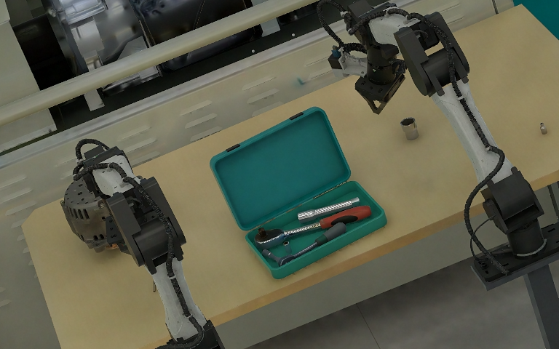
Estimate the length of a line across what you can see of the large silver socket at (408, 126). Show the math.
Physical size ≈ 4.8 cm
Edge pixels: (406, 117), (413, 140)
Size in pixels = √((413 - 406)² + (140 - 117)²) = 24 px
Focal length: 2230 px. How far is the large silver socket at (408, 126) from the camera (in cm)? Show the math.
Distance = focal length × physical size / size in pixels = 2230 × 4.8 / 24 = 446.0 cm
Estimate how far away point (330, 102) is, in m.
4.721
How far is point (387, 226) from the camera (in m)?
4.285
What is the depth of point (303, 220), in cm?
436.4
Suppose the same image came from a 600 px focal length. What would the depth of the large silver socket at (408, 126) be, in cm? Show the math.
Distance = focal length × physical size / size in pixels = 600 × 4.8 / 24 = 120.0 cm
